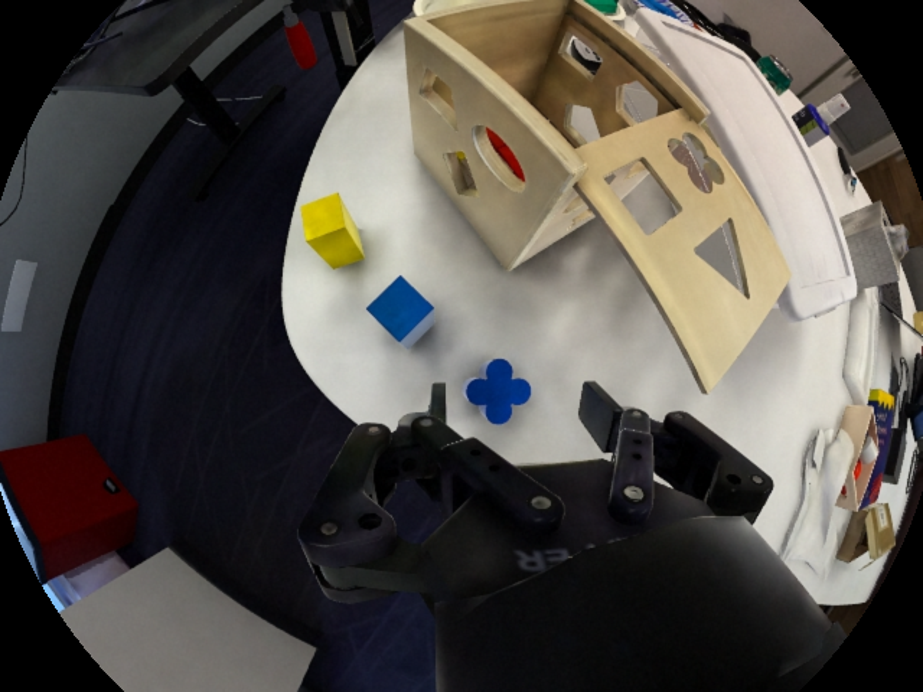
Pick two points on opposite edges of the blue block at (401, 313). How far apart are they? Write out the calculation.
Real size ~ 2.9 cm
Edge pixels: (386, 329), (421, 294)
Size in pixels = sqrt((421 - 386)**2 + (329 - 294)**2) = 49 px
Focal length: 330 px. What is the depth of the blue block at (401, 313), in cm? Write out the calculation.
Depth = focal length * real size / size in pixels = 330 * 2.9 / 49 = 19.5 cm
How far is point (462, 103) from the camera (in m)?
0.147
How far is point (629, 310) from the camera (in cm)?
26.6
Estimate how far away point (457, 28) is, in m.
0.138
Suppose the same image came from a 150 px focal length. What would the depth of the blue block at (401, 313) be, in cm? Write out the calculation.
Depth = focal length * real size / size in pixels = 150 * 2.9 / 49 = 8.9 cm
